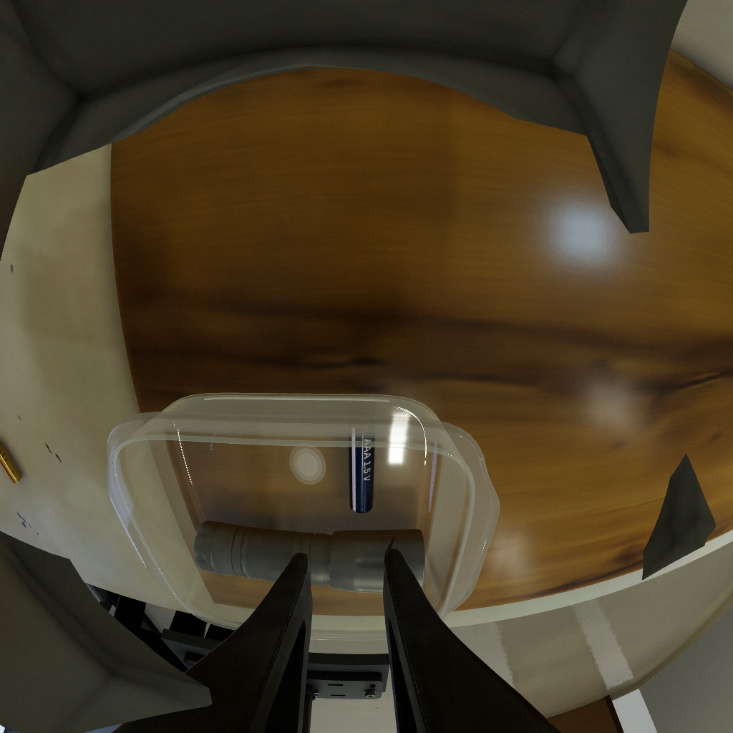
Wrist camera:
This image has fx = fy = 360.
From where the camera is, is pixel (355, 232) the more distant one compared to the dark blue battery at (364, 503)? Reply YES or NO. NO
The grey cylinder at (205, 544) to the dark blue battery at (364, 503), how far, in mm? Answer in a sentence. The straight-line distance between the grey cylinder at (205, 544) and the dark blue battery at (364, 503) is 78 mm.
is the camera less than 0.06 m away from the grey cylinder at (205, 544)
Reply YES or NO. NO
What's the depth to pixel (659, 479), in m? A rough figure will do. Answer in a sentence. Measured from the camera, pixel (659, 479) is 0.17 m away.
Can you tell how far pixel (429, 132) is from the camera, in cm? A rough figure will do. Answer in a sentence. Pixel (429, 132) appears at a camera distance of 11 cm.
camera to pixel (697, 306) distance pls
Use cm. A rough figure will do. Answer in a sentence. Pixel (697, 306) has a depth from the camera of 13 cm.
